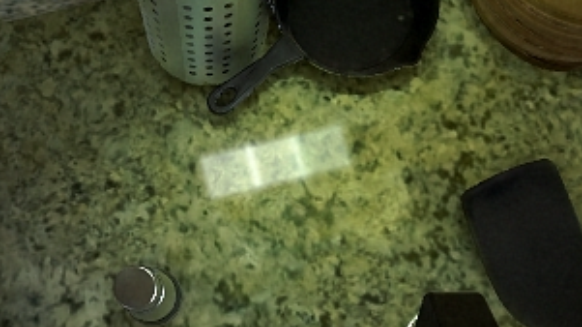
Q1. how far is the black spatula near (x=540, y=266) from the black round pan near (x=339, y=8) in real life
(in inches) Reply in plain English.
A1. It comes to 12.0 inches.

Q2. In this picture, how far from the camera is the pepper mill near (x=149, y=304)? (in inches) Reply in plain English.
A2. The pepper mill near (x=149, y=304) sits about 15.8 inches away.

Q3. please estimate depth for the black round pan near (x=339, y=8)
(in inches) Reply in plain English.
A3. That's 24.7 inches.

Q4. How far would I have to move to get from the point at (x=215, y=275) to the pepper mill near (x=149, y=304) in a straight line? (in inches) Reply in plain English.
A4. Best guess: 5.8 inches.

